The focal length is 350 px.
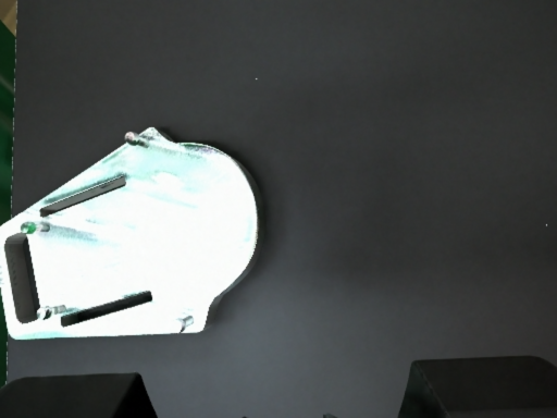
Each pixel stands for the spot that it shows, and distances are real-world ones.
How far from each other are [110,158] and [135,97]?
2.77 inches

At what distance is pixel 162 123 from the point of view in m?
0.342

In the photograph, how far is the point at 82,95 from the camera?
1.211 ft

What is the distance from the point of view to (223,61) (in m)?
0.331

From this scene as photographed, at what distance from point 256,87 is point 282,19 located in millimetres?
67

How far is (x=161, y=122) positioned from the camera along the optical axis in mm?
343

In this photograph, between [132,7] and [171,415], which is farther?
[132,7]

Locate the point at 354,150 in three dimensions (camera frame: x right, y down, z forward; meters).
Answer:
(0.064, -0.049, 0.294)

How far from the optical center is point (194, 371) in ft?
1.033

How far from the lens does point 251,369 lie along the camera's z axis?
30.2 centimetres

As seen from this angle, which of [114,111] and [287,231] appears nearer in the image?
[287,231]

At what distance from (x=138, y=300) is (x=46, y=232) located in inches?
4.48

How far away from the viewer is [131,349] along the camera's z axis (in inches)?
13.08

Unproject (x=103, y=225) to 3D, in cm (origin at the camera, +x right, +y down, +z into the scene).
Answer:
(-16.3, 1.6, 32.5)

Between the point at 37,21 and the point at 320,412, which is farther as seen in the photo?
the point at 37,21

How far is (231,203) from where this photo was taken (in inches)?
11.63

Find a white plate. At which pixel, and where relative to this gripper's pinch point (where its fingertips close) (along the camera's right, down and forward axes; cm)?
(213,214), offset (-5.9, -8.4, 15.5)

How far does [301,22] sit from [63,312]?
0.348 metres
